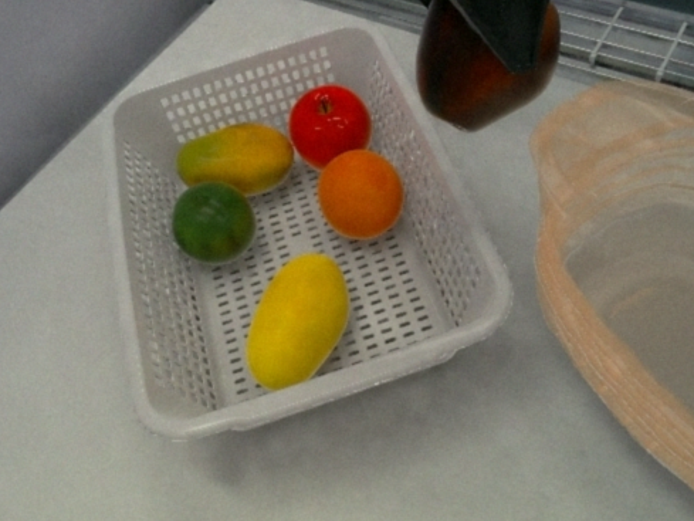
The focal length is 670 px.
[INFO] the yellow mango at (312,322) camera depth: 51.0 centimetres
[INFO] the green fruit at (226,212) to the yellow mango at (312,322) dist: 13.2 centimetres
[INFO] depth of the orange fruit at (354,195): 55.8 centimetres
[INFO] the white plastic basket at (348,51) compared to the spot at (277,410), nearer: The spot at (277,410)
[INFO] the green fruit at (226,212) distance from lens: 57.3 centimetres
